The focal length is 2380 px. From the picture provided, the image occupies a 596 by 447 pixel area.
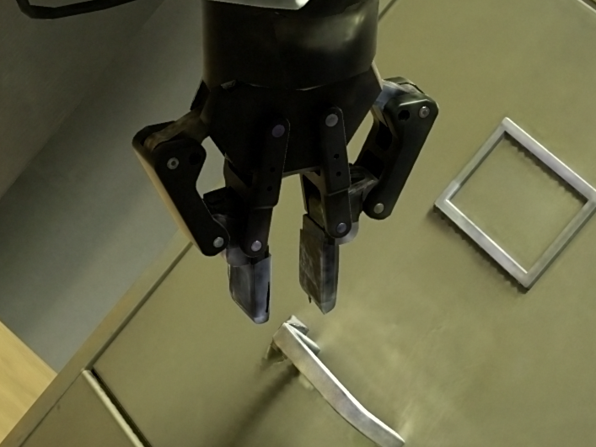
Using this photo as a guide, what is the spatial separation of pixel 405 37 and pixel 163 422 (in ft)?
0.751

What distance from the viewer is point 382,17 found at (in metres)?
1.224

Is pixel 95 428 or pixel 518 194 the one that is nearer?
pixel 518 194

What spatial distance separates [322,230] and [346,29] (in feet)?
0.368

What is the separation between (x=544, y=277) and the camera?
1.053 m

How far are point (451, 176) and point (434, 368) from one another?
0.105 m

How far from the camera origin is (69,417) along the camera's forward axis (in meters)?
1.233

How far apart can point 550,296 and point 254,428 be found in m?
0.172

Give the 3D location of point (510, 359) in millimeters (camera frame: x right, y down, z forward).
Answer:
(93, 59, 1042)

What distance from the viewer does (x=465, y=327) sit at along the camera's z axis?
107.1cm

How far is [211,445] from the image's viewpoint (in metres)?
1.148

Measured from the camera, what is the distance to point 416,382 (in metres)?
1.075

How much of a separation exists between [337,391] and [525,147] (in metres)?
0.146

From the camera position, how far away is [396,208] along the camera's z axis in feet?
3.750

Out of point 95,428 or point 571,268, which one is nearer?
point 571,268

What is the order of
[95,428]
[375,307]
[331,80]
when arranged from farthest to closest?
1. [95,428]
2. [375,307]
3. [331,80]

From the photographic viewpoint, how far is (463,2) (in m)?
1.186

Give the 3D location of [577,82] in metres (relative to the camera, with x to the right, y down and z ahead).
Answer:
(0.129, -0.065, 1.102)

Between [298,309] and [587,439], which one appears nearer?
[587,439]

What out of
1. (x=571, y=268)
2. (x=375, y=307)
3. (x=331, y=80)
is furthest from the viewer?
(x=375, y=307)

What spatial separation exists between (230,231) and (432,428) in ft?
0.419

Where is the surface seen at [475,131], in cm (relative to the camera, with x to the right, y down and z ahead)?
(8.4, -4.4, 113.2)

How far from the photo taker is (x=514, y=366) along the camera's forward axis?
103.8cm
